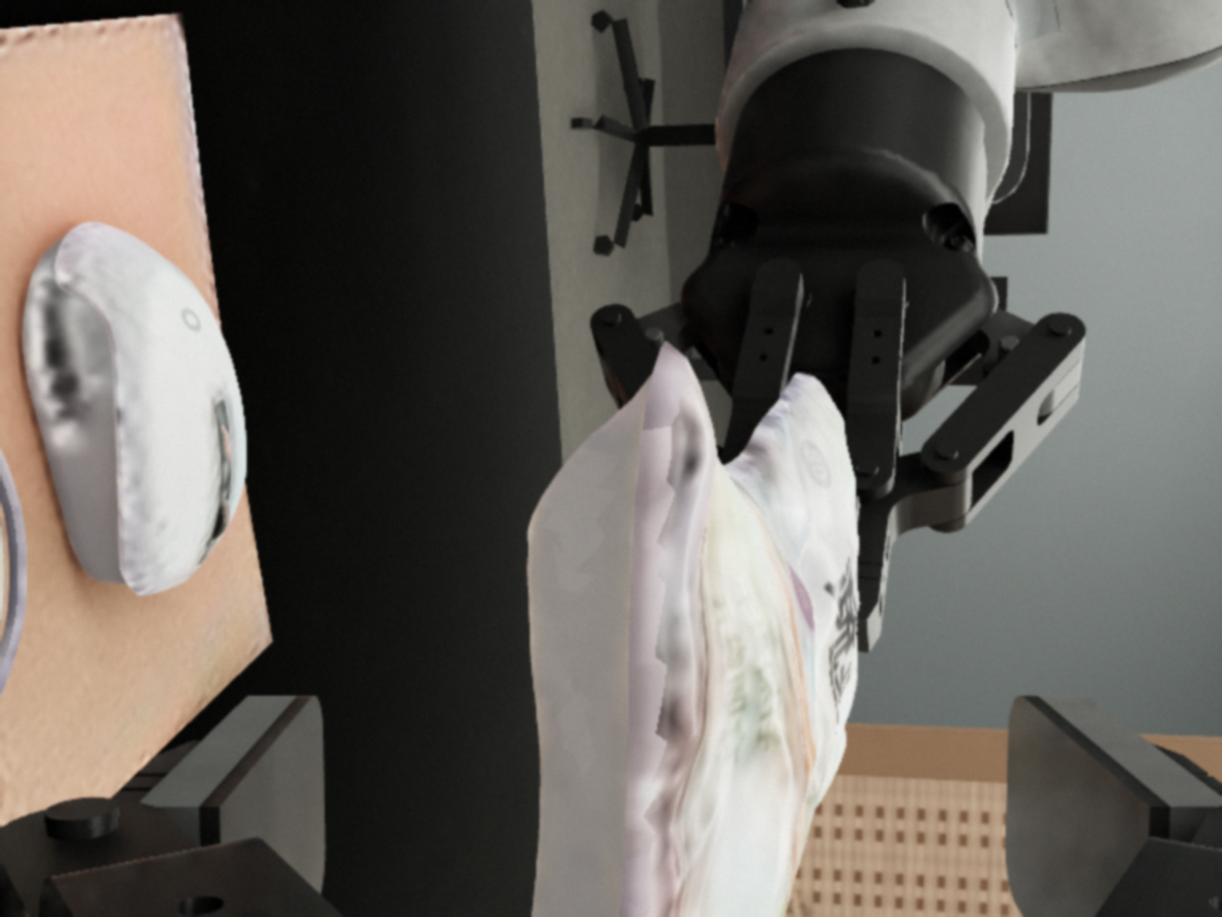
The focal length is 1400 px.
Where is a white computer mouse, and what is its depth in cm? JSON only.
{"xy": [121, 387], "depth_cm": 35.2}
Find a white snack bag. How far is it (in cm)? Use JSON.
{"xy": [680, 591], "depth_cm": 14.7}
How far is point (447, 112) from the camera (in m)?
0.66
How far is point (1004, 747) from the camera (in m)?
0.95
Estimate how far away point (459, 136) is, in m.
0.68
